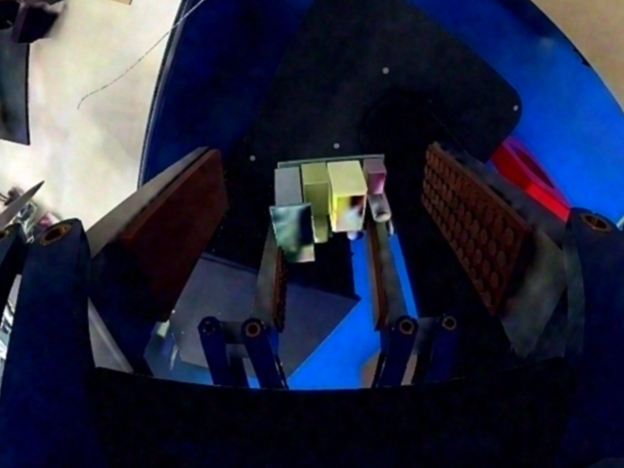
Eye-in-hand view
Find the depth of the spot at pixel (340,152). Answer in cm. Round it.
The depth is 66 centimetres.
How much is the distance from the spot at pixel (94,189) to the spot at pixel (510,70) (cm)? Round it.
Straight line: 118 centimetres.
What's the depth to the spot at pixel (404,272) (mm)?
That's 1486 millimetres.
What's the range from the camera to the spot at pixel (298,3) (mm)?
728 millimetres or so.
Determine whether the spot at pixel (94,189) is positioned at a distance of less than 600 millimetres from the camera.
Yes
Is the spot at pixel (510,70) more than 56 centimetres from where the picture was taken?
Yes
